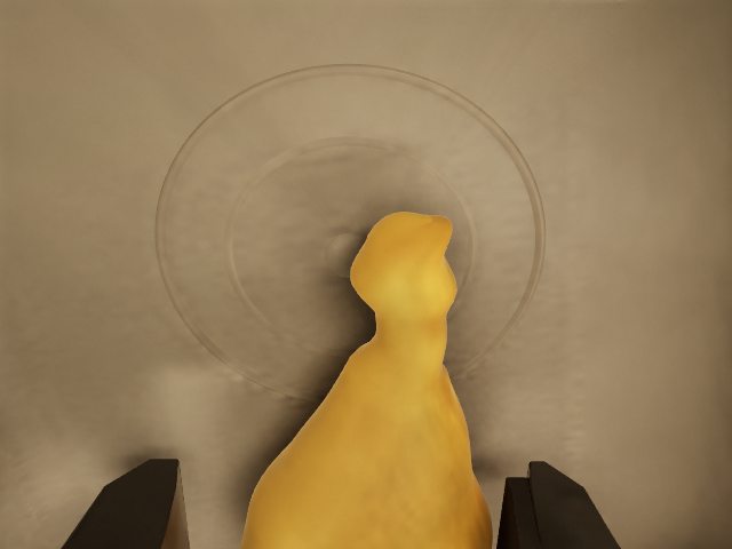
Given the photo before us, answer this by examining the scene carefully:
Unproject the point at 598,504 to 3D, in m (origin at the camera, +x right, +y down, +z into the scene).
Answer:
(0.045, 0.045, 0.155)

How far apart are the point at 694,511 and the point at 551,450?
34 millimetres

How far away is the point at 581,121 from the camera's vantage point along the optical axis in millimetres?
115

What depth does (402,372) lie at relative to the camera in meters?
0.114

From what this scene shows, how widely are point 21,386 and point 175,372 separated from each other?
2.7 cm

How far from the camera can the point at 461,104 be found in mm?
113

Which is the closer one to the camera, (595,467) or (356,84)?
(356,84)

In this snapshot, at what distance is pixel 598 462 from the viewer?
150 millimetres

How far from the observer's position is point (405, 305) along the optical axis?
10.9cm

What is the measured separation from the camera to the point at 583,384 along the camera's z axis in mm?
140

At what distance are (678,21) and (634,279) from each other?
0.134ft

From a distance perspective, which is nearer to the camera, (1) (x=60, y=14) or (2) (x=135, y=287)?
(1) (x=60, y=14)

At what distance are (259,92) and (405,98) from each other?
0.021 meters

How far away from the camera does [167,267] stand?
12.7cm

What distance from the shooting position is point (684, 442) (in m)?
0.147

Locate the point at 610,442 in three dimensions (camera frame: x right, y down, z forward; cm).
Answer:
(4.5, 3.1, 14.7)

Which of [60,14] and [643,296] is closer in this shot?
[60,14]
